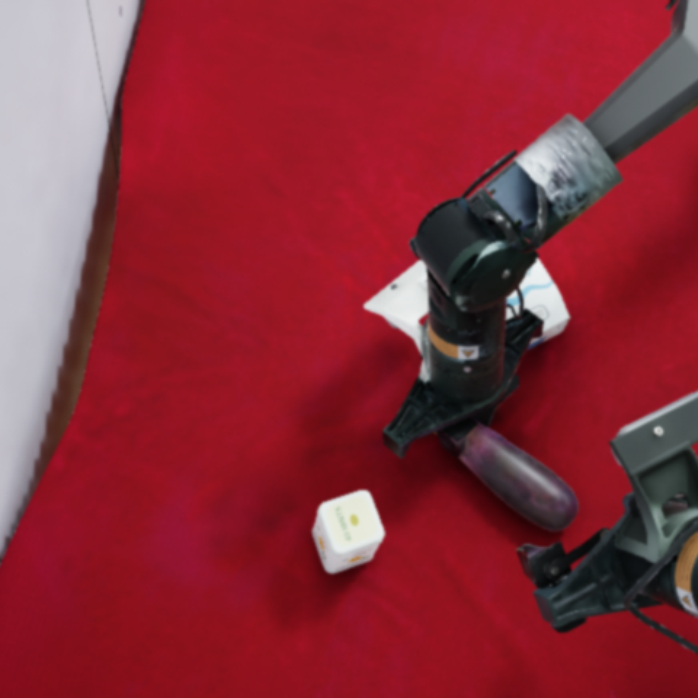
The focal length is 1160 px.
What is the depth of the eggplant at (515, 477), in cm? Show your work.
True size: about 4.2 cm
Opposite edges: (501, 498), (531, 456)
Size in the image = sqrt((531 - 501)^2 + (498 - 456)^2) = 52 px
Distance = focal length * true size / size in the image = 1160 * 4.2 / 52 = 93.7 cm
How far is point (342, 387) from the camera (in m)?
1.001
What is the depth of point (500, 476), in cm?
95.6
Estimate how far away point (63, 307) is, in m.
1.017
